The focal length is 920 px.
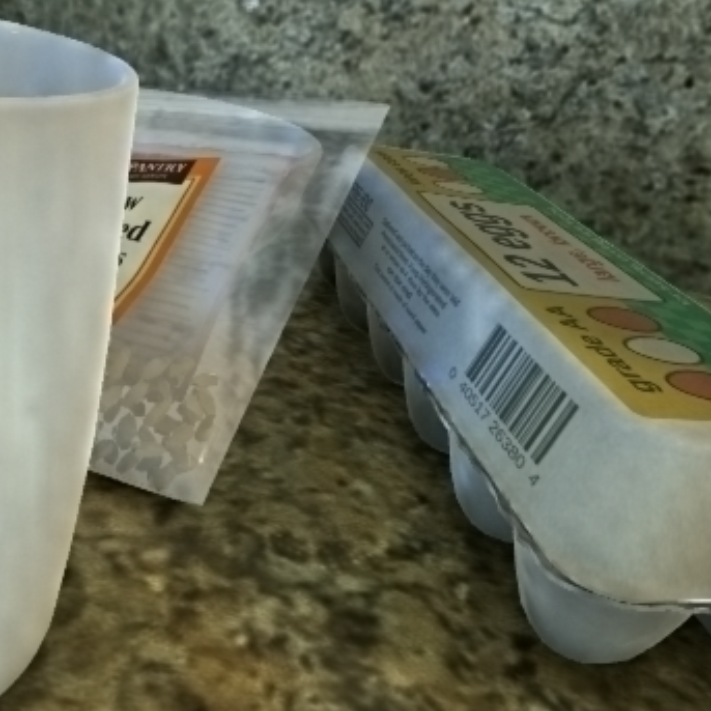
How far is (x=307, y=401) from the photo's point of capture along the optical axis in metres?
0.326

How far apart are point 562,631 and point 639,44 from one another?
38.2 cm

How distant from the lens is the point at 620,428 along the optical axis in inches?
8.14

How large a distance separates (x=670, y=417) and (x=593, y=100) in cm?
35.1

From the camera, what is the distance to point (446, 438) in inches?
11.90

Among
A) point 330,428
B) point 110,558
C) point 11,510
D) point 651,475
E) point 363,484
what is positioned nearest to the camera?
point 11,510

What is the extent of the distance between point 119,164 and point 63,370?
35 mm

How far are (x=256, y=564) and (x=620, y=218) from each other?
375 mm

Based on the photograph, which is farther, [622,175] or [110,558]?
[622,175]

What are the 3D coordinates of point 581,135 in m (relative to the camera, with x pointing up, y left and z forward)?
(0.127, -0.131, 0.525)

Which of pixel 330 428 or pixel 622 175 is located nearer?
pixel 330 428

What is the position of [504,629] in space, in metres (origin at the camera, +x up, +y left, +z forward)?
(-0.069, -0.038, 0.237)

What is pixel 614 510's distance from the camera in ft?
0.670

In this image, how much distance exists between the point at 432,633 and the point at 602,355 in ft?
0.267

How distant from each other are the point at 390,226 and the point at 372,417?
2.84 inches

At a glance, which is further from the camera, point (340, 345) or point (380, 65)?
point (380, 65)

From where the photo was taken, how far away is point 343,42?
0.530 m

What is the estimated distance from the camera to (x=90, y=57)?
175 mm

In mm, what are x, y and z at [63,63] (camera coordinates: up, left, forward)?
(59, 59, 180)

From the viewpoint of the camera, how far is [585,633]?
21.8 centimetres

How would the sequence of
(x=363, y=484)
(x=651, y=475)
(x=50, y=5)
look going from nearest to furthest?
1. (x=651, y=475)
2. (x=363, y=484)
3. (x=50, y=5)

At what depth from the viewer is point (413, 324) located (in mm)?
299

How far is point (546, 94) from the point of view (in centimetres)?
52.0
